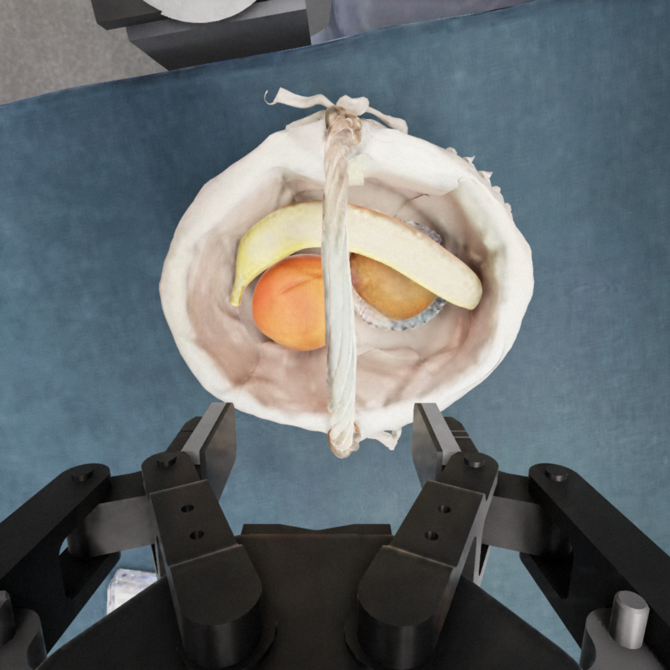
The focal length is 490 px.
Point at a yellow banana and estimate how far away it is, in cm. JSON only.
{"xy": [441, 266], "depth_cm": 32.5}
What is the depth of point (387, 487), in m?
0.49
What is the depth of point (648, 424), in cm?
46.9
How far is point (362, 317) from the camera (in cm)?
39.5
